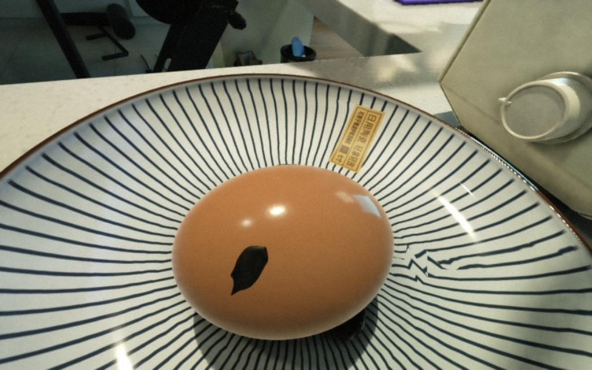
A grasp on the brown egg at [301, 277] requires a jaw opening of about 4.9 cm.
The camera sees the brown egg at [301, 277] at a depth of 5.0 cm.
